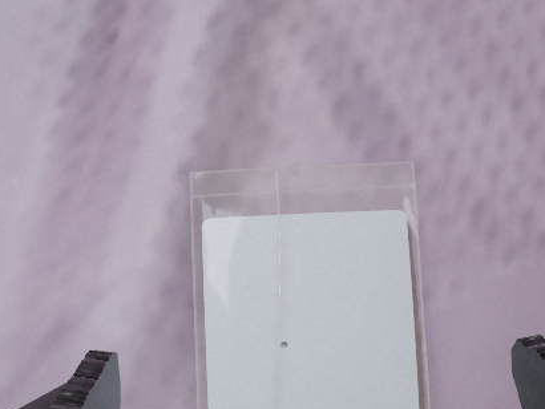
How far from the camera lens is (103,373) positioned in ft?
0.38

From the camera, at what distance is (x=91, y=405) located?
10.7 cm

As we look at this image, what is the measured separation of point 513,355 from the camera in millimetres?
128

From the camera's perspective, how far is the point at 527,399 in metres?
0.12

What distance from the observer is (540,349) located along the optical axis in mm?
118
